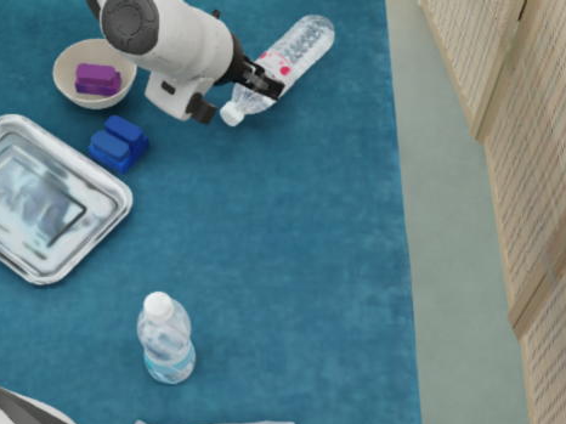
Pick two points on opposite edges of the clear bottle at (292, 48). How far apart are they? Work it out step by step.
Actual size: about 6.1 cm
Endpoints: (281, 36), (310, 66)
Size in pixels = sqrt((310 - 281)^2 + (66 - 36)^2) = 42 px
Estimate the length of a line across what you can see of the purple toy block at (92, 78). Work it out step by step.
Actual size: about 6.4 cm
Endpoints: (76, 77), (121, 82)
Size in pixels = sqrt((121 - 76)^2 + (82 - 77)^2) = 45 px
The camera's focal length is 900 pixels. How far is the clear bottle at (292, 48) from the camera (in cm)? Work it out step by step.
Distance = focal length * actual size / size in pixels = 900 * 6.1 / 42 = 130.7 cm
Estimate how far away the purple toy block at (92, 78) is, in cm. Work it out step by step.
Distance = focal length * actual size / size in pixels = 900 * 6.4 / 45 = 128.0 cm
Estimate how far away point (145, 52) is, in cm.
98.3
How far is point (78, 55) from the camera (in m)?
1.338
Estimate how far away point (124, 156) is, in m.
1.255
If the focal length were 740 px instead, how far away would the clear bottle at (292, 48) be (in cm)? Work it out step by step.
Distance = focal length * actual size / size in pixels = 740 * 6.1 / 42 = 107.5 cm
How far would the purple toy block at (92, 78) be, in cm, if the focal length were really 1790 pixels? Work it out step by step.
Distance = focal length * actual size / size in pixels = 1790 * 6.4 / 45 = 254.6 cm
